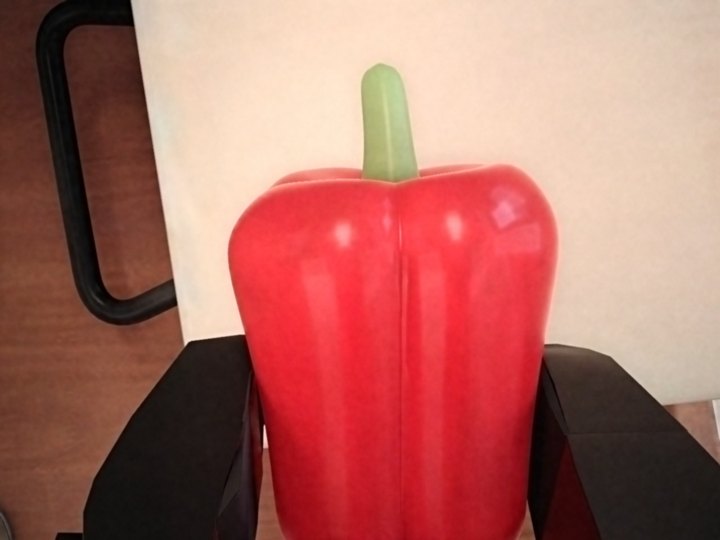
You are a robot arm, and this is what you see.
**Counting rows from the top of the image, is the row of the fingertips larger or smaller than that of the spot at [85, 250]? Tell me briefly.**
The row number is larger for the fingertips.

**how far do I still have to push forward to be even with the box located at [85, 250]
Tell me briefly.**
Close to 9.6 centimeters.

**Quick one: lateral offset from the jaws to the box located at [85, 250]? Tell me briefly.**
Should be 9.0 centimeters left.

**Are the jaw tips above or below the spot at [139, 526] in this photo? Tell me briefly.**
In the photo, the jaw tips are above the spot at [139, 526].

